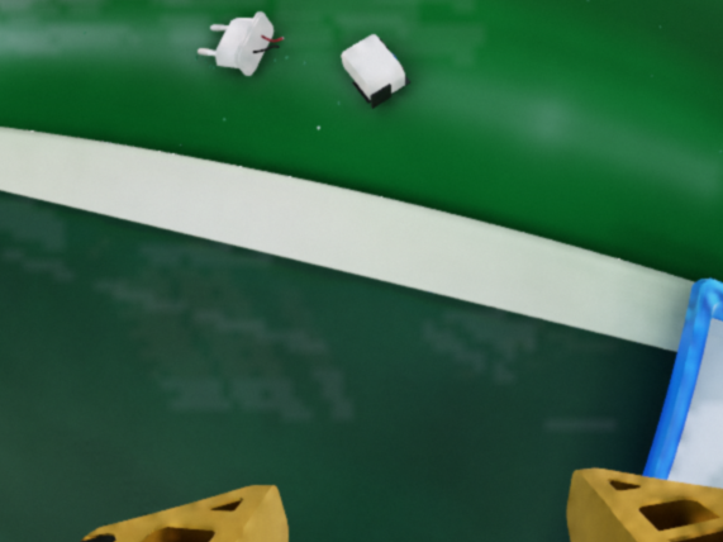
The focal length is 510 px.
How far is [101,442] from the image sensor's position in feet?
0.848

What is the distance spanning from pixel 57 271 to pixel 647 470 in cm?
34.4

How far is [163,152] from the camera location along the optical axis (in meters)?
0.269

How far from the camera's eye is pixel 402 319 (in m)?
0.253

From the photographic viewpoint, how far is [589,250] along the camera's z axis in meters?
0.257

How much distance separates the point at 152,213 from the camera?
0.266 m

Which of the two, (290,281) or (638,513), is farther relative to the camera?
(290,281)

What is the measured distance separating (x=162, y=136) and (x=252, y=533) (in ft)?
0.854

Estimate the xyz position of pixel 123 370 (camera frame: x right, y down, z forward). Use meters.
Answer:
(-0.135, 0.053, 0.261)

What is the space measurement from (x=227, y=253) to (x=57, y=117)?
0.165 m

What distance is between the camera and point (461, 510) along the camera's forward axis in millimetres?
242

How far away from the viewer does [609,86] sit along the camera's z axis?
0.868 ft

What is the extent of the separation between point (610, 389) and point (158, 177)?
27.3 cm

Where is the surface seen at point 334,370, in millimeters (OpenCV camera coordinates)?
(-14, 50, 253)

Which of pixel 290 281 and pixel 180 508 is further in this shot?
pixel 290 281

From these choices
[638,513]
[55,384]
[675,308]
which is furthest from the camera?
[55,384]

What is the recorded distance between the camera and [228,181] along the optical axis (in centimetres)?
26.4
